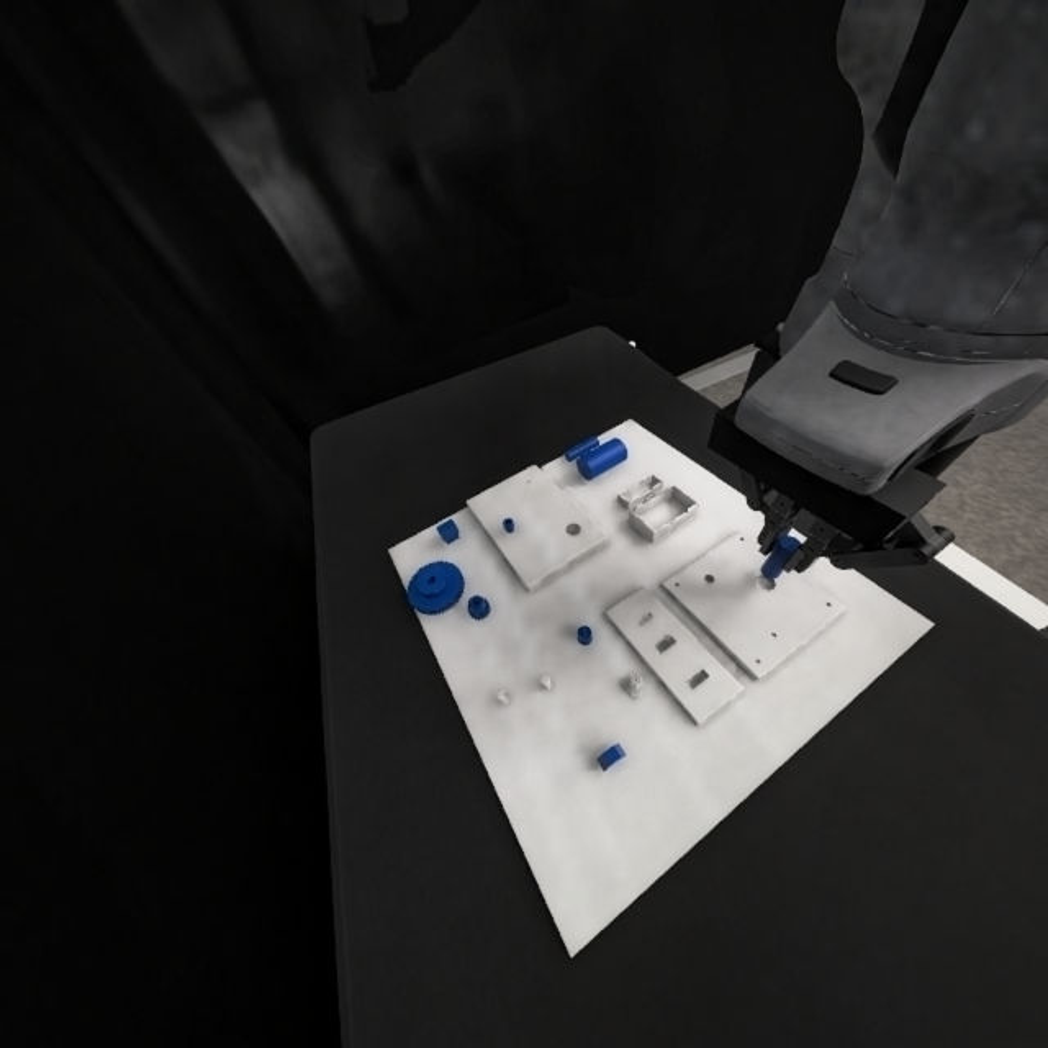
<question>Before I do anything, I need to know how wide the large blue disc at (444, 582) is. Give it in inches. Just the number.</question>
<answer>2.4</answer>
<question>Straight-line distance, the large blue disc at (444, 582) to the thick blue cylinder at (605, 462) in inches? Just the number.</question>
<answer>9.5</answer>
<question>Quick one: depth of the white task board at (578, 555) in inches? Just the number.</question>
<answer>15.7</answer>
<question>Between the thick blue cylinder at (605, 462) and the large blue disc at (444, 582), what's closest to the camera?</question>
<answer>large blue disc</answer>
